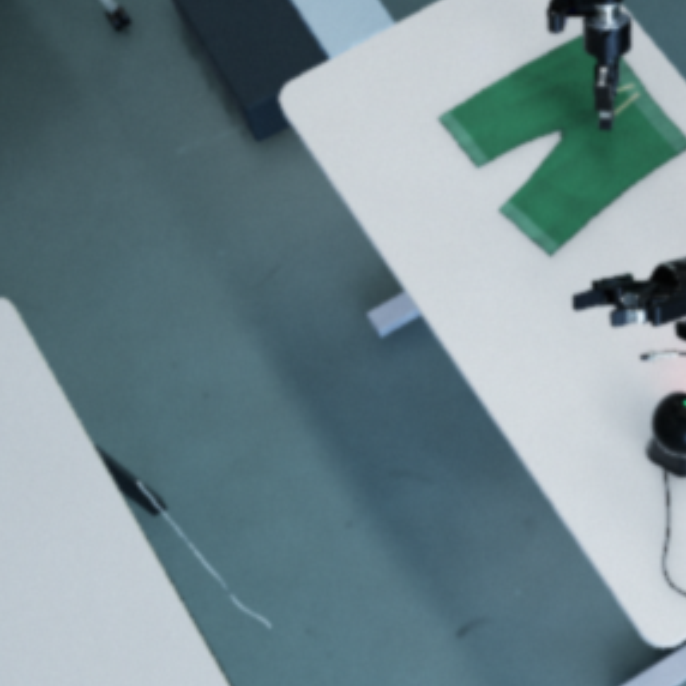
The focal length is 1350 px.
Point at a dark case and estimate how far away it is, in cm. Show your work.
Position in the image: (250, 27)
Opposite edges: (209, 63), (294, 10)
Size in pixels = √((294 − 209)² + (63 − 10)²) = 100 px
Actual size ≈ 23.7 cm
Distance from the camera = focal length × actual size / size in pixels = 1350 × 23.7 / 100 = 319.9 cm
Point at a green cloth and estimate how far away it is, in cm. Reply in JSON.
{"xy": [632, 154], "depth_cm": 225.9}
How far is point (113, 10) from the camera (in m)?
3.30
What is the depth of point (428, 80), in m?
2.34
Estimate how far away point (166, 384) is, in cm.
301.8
